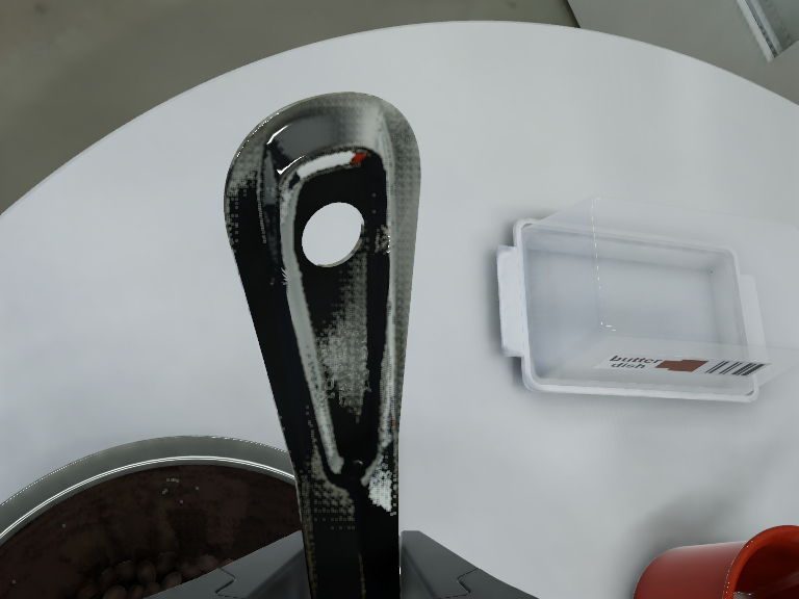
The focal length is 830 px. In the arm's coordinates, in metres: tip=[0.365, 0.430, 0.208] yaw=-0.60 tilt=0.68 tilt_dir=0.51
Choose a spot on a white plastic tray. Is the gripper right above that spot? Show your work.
White plastic tray: pixel (515, 344)
Going straight down, the gripper lands at: (217, 569)
Gap right in the image ≈ 0.147 m
Gap up in the image ≈ 0.114 m
Image right, in the arm's axes = (cos(yaw), sin(yaw)) = (cos(-0.60), sin(-0.60)) = (0.825, -0.565)
Image up, in the arm's axes = (-sin(yaw), cos(yaw)) = (0.565, 0.825)
Move = gap right * image right + gap up * image up = 0.147 * (0.825, -0.565) + 0.114 * (0.565, 0.825) = (0.186, 0.011) m
Target = tip + move = (0.365, 0.430) + (0.186, 0.011) = (0.551, 0.441) m
Length of the move = sqrt(0.186^2 + 0.011^2) = 0.186 m
Lined up (within 0.02 m)? 0.186 >= 0.02, so no
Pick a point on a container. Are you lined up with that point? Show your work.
Container: pixel (724, 328)
Going straight down, the gripper lands at: (217, 569)
Gap right in the image ≈ 0.234 m
Gap up in the image ≈ 0.115 m
Image right, in the arm's axes = (cos(yaw), sin(yaw)) = (cos(-0.60), sin(-0.60)) = (0.825, -0.565)
Image up, in the arm's axes = (-sin(yaw), cos(yaw)) = (0.565, 0.825)
Move = gap right * image right + gap up * image up = 0.234 * (0.825, -0.565) + 0.115 * (0.565, 0.825) = (0.258, -0.037) m
Target = tip + move = (0.365, 0.430) + (0.258, -0.037) = (0.623, 0.393) m
Length of the move = sqrt(0.258^2 + (-0.037)^2) = 0.261 m
Lined up (within 0.02 m)? 0.261 >= 0.02, so no
